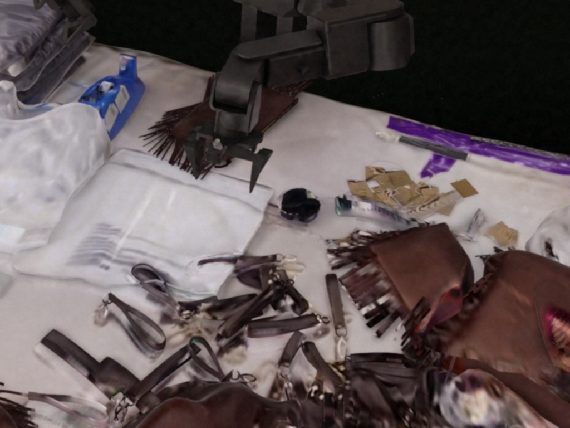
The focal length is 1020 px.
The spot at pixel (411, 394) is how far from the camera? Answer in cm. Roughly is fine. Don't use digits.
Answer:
one hundred seventy-three centimetres
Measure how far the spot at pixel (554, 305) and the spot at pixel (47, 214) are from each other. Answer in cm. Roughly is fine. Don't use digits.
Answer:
ninety-four centimetres
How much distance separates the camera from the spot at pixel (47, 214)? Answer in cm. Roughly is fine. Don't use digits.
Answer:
one hundred ninety-one centimetres
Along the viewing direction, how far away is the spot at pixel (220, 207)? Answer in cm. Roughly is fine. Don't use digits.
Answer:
two hundred two centimetres
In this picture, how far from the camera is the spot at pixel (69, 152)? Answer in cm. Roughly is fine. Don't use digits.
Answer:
one hundred ninety-nine centimetres
